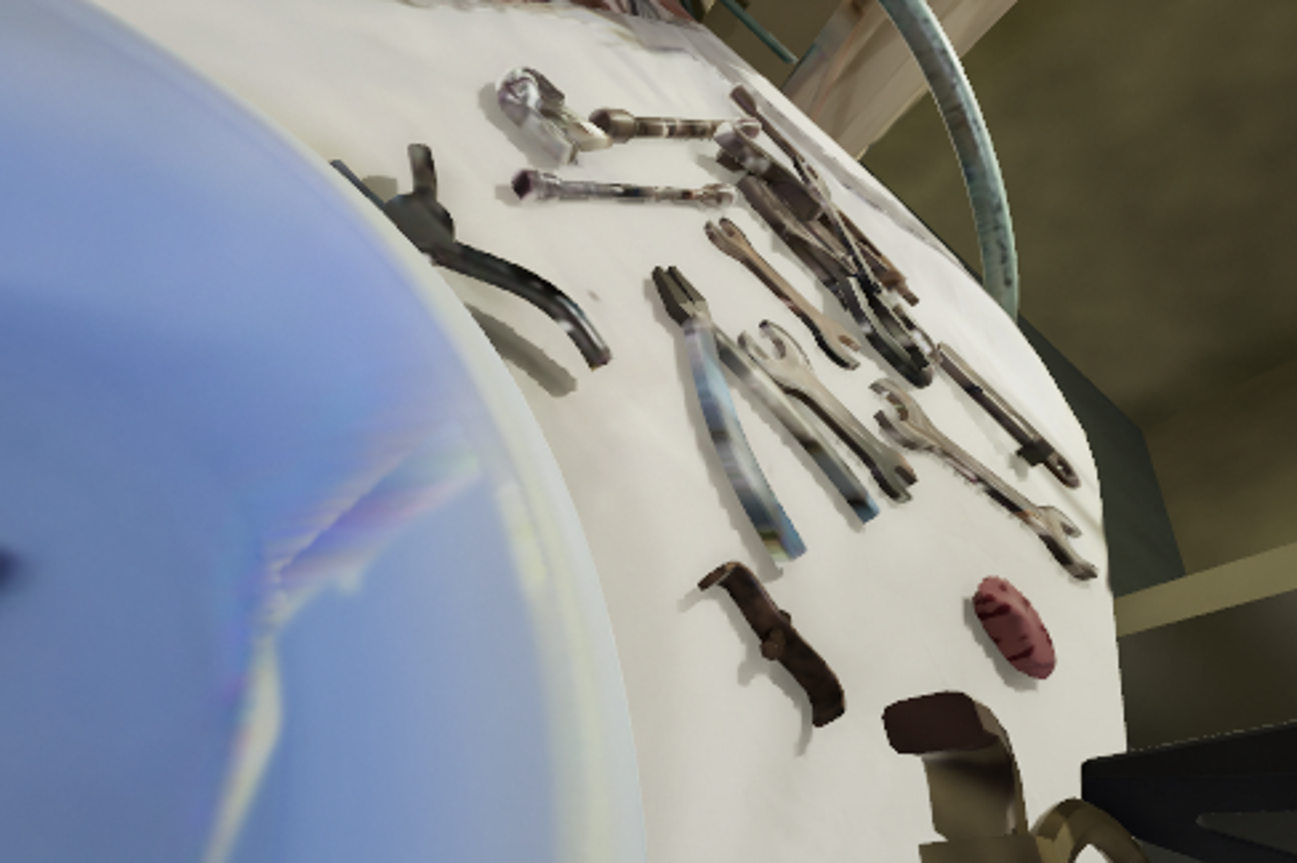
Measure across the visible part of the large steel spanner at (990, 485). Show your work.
Real size ≈ 18.0 cm
Edge pixels: (897, 413), (1099, 570)
Apparent size = √((1099 − 897)² + (570 − 413)²) = 256 px
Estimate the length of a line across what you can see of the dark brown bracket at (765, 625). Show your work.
Real size ≈ 6.6 cm
Edge pixels: (716, 567), (841, 715)
Apparent size = √((841 − 716)² + (715 − 567)²) = 194 px
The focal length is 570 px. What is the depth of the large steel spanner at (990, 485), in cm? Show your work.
Distance = focal length × real size ÷ apparent size = 570 × 18.0 ÷ 256 = 40.1 cm
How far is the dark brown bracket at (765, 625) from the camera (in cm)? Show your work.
Distance = focal length × real size ÷ apparent size = 570 × 6.6 ÷ 194 = 19.4 cm
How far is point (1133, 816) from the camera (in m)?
0.094
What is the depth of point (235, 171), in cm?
12.5
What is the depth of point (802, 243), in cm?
44.1
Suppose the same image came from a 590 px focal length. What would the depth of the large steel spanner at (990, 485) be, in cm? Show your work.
Distance = focal length × real size ÷ apparent size = 590 × 18.0 ÷ 256 = 41.5 cm
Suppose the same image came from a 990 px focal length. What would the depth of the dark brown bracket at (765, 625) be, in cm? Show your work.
Distance = focal length × real size ÷ apparent size = 990 × 6.6 ÷ 194 = 33.7 cm
